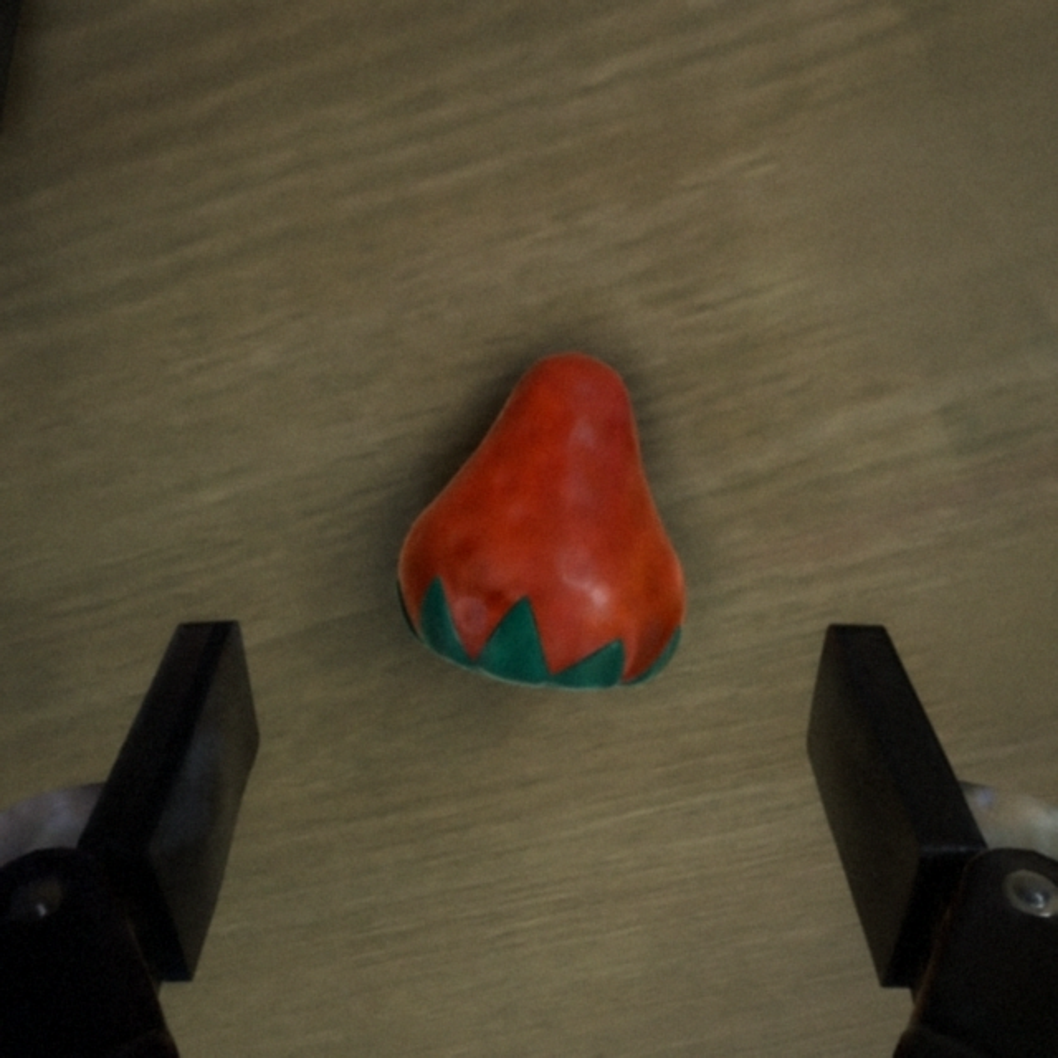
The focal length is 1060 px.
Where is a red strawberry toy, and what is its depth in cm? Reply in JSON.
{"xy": [523, 590], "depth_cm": 14.6}
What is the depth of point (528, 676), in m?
0.148
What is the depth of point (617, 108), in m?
0.151
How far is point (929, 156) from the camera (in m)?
0.154
